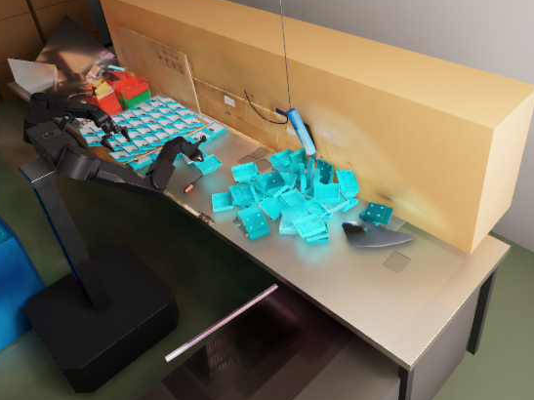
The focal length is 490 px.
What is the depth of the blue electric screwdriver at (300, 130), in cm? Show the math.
Real size ~ 30.9 cm
Edges: (289, 108), (317, 162)
Size in the image = sqrt((317 - 289)**2 + (162 - 108)**2) = 61 px
Distance from the camera = focal length * real size / size in the image = 490 * 30.9 / 61 = 248.2 cm
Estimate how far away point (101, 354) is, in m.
2.332
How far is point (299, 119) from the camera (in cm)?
231.9
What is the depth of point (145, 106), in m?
3.106
